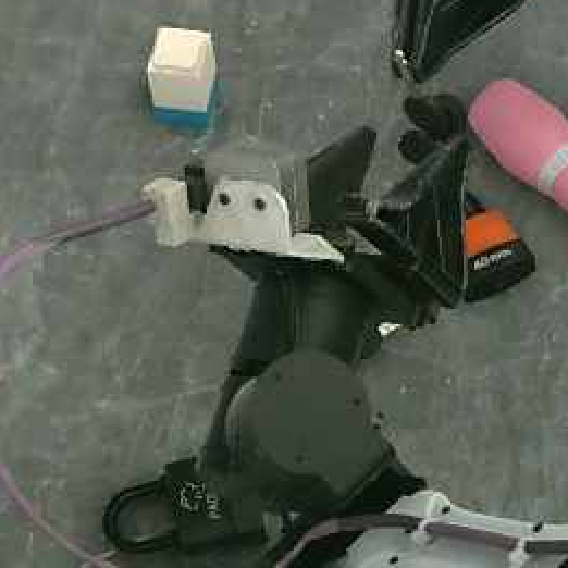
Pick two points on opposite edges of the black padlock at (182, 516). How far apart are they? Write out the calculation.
Physical size: about 5.5 cm
Edge pixels: (173, 461), (189, 556)
Apparent size = sqrt((189 - 173)^2 + (556 - 461)^2) = 96 px
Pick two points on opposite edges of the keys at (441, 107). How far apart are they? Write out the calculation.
Physical size: about 3.3 cm
Edge pixels: (405, 109), (467, 106)
Apparent size = sqrt((467 - 405)^2 + (109 - 106)^2) = 62 px
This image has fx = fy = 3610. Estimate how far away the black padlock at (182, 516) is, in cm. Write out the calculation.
Distance from the camera = focal length * physical size / apparent size = 3610 * 5.5 / 96 = 206.8 cm
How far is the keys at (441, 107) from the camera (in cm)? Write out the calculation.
Distance from the camera = focal length * physical size / apparent size = 3610 * 3.3 / 62 = 192.1 cm
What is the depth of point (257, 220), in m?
1.655
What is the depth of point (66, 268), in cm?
211.6
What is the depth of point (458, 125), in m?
1.820
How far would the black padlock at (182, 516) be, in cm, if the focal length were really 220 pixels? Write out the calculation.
Distance from the camera = focal length * physical size / apparent size = 220 * 5.5 / 96 = 12.6 cm
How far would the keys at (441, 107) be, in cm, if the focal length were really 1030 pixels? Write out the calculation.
Distance from the camera = focal length * physical size / apparent size = 1030 * 3.3 / 62 = 54.8 cm
